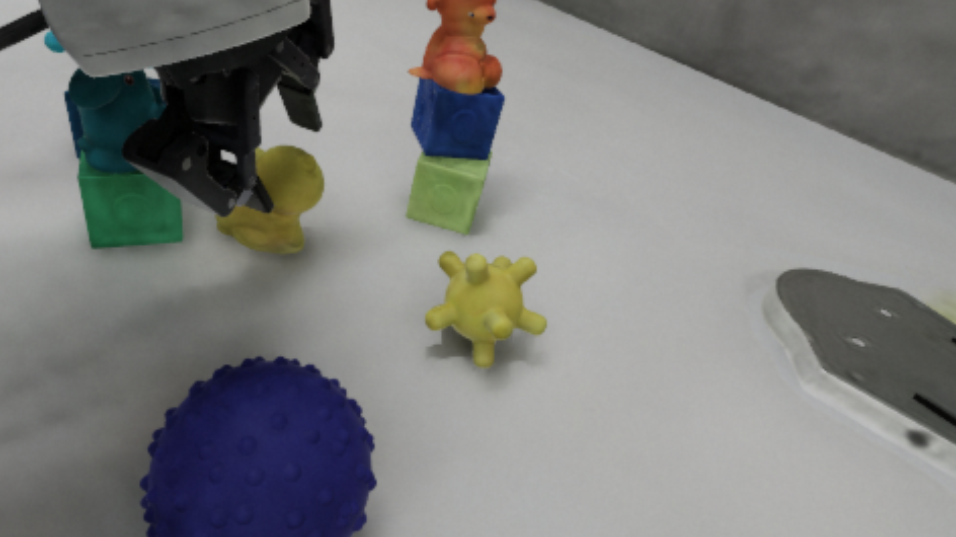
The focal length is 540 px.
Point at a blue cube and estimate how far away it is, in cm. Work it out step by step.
Pixel: (476, 114)
Opposite edges: (451, 157), (460, 93)
Apparent size = √((460 − 451)² + (157 − 93)²) = 65 px
Physical size ≈ 5.0 cm
Depth = focal length × physical size / apparent size = 540 × 5.0 / 65 = 41.5 cm
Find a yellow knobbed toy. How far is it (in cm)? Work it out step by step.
Pixel: (483, 286)
Opposite edges: (433, 307), (544, 316)
Apparent size = √((544 − 433)² + (316 − 307)²) = 111 px
Physical size ≈ 6.7 cm
Depth = focal length × physical size / apparent size = 540 × 6.7 / 111 = 32.6 cm
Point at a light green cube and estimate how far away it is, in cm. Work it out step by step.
Pixel: (436, 191)
Opposite edges: (413, 176), (481, 193)
Apparent size = √((481 − 413)² + (193 − 176)²) = 70 px
Physical size ≈ 5.4 cm
Depth = focal length × physical size / apparent size = 540 × 5.4 / 70 = 41.7 cm
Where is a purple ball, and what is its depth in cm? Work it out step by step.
Pixel: (266, 489)
Opposite edges: (148, 449), (364, 509)
Apparent size = √((364 − 148)² + (509 − 449)²) = 224 px
Physical size ≈ 7.8 cm
Depth = focal length × physical size / apparent size = 540 × 7.8 / 224 = 18.8 cm
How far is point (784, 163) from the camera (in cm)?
73.4
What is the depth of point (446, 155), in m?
0.424
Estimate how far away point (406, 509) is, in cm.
25.3
